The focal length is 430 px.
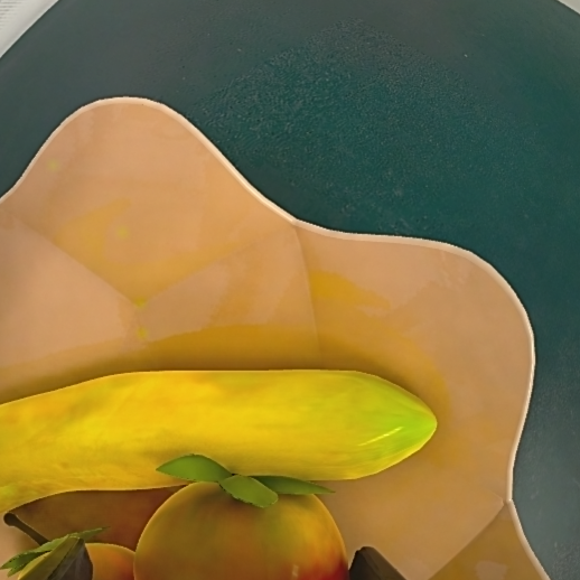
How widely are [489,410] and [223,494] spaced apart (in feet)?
0.20

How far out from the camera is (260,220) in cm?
10.4

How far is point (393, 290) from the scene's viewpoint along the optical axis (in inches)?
3.69

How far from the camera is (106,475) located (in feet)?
0.30

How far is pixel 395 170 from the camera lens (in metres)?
0.17

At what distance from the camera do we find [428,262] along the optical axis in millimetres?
88

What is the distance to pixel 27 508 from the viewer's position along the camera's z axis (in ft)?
0.38

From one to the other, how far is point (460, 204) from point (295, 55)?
103 millimetres

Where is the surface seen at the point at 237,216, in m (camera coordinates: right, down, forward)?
(-0.013, -0.018, 0.104)

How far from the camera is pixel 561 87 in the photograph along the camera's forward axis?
19.1 centimetres

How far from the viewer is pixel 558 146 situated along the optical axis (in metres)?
0.18

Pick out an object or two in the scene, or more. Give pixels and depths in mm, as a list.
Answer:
- yellow fruit (262, 426): 86 mm
- red fruit (264, 543): 75 mm

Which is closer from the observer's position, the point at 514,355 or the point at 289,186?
the point at 514,355

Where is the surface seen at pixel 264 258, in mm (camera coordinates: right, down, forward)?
(-6, -8, 108)

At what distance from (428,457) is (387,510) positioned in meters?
0.02

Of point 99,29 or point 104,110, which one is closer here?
point 104,110

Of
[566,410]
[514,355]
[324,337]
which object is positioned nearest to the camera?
[514,355]

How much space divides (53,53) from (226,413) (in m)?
0.22
